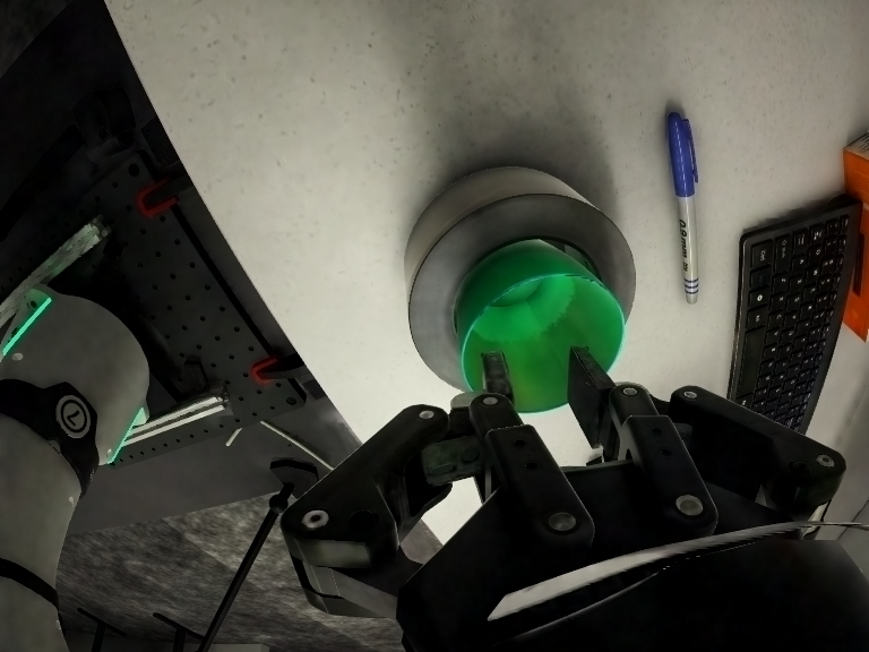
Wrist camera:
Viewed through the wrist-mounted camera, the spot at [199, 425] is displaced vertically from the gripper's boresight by 182 millimetres down.
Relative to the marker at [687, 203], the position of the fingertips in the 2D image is lower.
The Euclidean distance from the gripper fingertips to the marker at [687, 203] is 157 millimetres.
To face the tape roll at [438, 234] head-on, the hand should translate 39 millimetres left and 49 millimetres up.
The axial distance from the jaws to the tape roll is 39 millimetres.
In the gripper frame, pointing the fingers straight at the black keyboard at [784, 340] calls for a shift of 260 millimetres right and 34 millimetres down.
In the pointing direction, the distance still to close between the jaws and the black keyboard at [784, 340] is 136 millimetres.
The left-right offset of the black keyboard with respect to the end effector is 260 millimetres right.
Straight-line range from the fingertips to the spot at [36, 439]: 335 millimetres.
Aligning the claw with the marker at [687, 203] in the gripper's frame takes 109 millimetres right and 70 millimetres up.
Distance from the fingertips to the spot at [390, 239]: 115 millimetres.
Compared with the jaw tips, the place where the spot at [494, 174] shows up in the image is higher.
